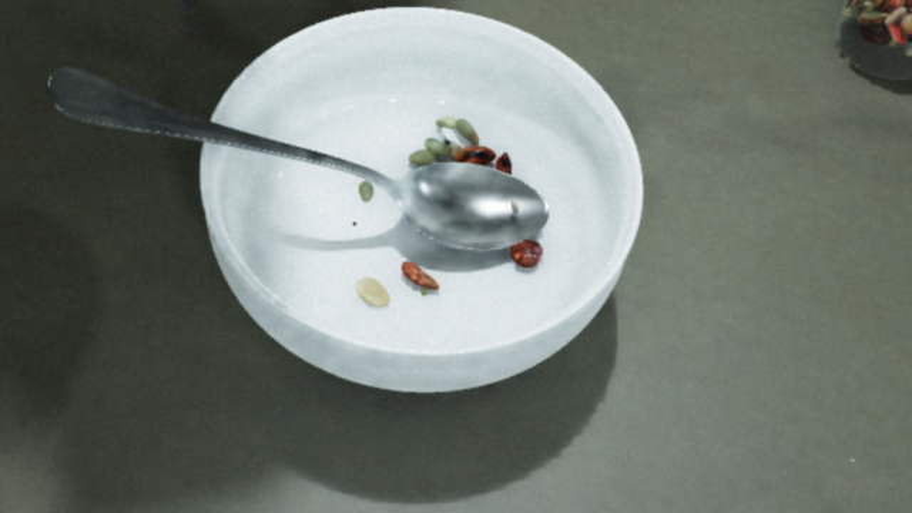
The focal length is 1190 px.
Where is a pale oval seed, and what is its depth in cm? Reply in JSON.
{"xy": [365, 288], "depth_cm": 46.8}
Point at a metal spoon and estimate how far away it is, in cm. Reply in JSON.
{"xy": [485, 221], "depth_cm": 48.8}
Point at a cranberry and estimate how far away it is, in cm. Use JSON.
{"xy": [522, 254], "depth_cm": 47.6}
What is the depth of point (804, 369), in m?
0.482
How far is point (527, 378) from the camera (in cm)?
46.9
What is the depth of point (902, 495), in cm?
45.4
